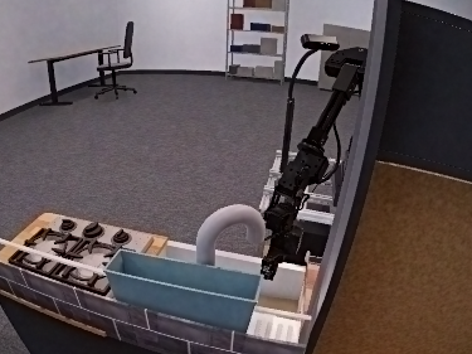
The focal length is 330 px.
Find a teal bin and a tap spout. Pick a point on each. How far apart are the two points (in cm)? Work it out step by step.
Teal bin: pixel (223, 291), depth ≈ 44.9 cm
Tap spout: pixel (212, 232), depth ≈ 42.0 cm
Offset across the image ≈ 8.4 cm
Depth offset = 44.9 - 42.0 = 2.9 cm
Total distance = √(offset across the image² + depth offset²) = √(8.4² + 2.9²) = 8.9 cm
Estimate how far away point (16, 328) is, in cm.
68.1
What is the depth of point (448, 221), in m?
0.285
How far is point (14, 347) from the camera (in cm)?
101.7
